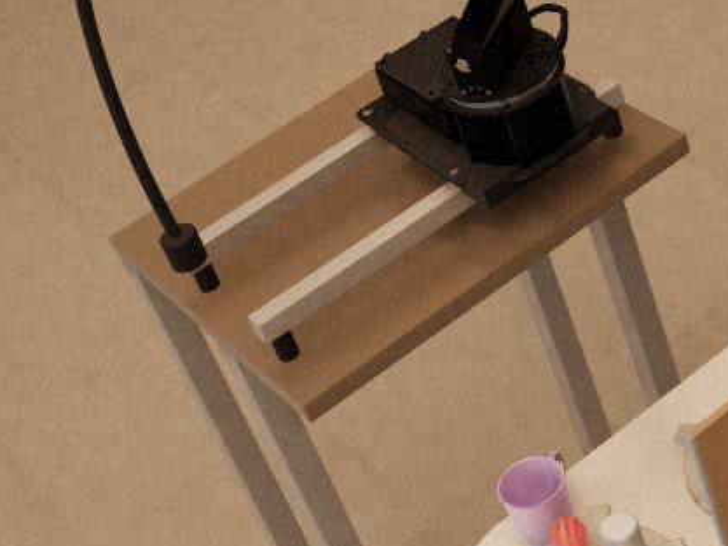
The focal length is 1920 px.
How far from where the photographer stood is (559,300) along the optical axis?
6.720ft

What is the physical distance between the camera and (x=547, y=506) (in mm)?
1404

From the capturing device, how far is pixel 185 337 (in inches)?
71.32

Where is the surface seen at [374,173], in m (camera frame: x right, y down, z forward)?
(0.009, -0.088, 1.705)

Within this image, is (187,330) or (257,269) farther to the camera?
(187,330)

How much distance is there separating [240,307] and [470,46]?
0.317m

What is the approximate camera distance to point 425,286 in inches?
61.31

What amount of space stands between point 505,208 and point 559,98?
0.127m

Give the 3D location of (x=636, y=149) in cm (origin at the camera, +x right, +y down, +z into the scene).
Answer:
(22.9, -10.4, 160.6)

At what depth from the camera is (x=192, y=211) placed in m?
1.752

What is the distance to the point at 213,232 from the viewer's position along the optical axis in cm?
163.2

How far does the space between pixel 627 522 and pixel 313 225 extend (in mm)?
598

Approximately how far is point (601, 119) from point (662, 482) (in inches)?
11.96

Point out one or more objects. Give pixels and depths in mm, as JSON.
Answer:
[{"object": "purple cup", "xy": [524, 482], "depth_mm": 1450}]

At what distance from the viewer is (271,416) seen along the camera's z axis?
165.2cm

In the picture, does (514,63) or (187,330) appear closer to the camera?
(514,63)

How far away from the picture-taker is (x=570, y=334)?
81.72 inches
